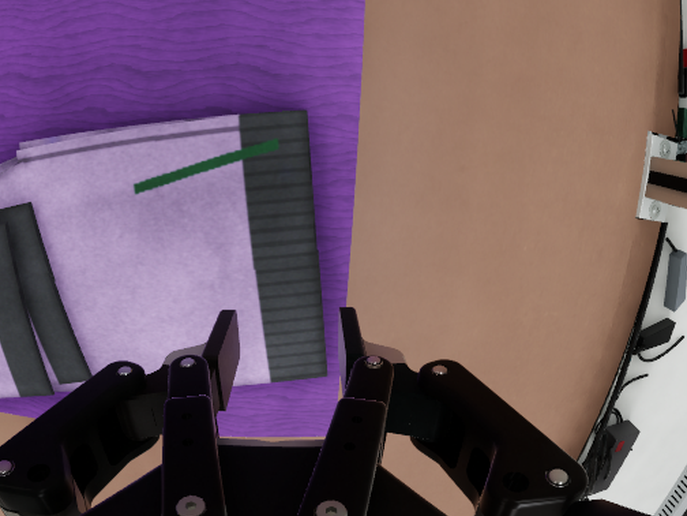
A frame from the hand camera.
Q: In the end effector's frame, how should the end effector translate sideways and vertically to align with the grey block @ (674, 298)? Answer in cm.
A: right by 40.9 centimeters, down by 7.9 centimeters
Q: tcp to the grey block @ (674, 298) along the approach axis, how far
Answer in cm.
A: 17.1 centimeters
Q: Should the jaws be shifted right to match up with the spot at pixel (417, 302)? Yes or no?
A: yes
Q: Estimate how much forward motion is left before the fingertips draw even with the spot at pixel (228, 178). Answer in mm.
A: 50 millimeters
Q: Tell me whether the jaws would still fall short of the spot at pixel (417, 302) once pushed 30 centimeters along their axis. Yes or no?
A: no
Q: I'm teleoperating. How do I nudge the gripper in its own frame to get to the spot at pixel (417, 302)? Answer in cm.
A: right by 9.2 centimeters, down by 5.9 centimeters, forward by 14.9 centimeters
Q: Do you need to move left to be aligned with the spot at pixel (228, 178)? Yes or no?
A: yes
